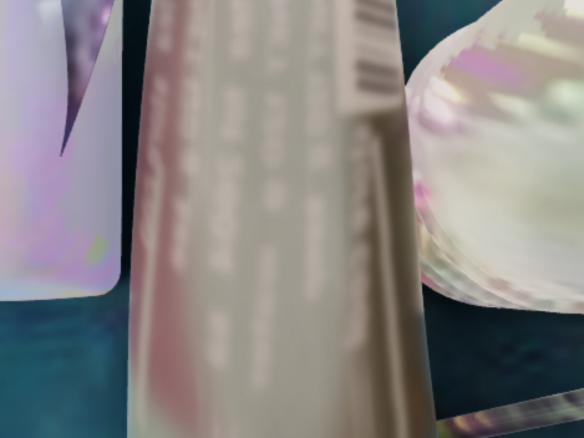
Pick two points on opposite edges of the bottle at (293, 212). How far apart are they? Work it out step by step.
True size ≈ 5.6 cm
Endpoints: (133, 212), (415, 212)
Size in the image = 415 − 133 = 282 px
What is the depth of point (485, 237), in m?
0.103
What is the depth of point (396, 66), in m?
0.106
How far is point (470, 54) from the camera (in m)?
0.098
